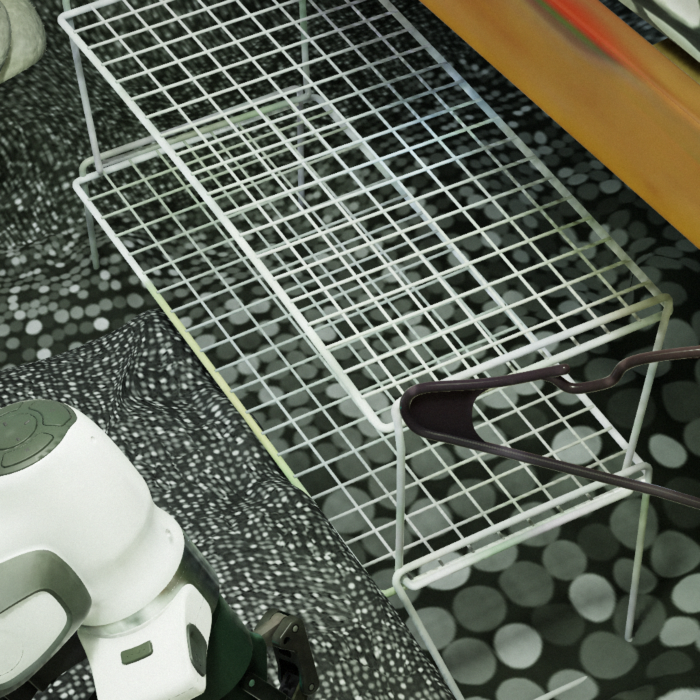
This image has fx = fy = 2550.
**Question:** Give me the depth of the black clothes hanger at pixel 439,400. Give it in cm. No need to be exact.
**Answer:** Approximately 151 cm.

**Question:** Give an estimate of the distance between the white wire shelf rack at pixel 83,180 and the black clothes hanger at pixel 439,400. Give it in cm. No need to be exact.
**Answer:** Roughly 84 cm in a straight line.

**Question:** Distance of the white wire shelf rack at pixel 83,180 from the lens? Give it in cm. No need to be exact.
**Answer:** I'd estimate 228 cm.

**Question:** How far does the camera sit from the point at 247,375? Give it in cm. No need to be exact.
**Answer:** Maybe 229 cm.

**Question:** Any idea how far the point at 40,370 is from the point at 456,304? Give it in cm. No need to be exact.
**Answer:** About 44 cm.

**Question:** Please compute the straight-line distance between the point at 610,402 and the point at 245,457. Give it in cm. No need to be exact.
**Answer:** That's roughly 38 cm.

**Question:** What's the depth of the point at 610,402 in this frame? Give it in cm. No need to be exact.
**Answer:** Somewhere near 225 cm.

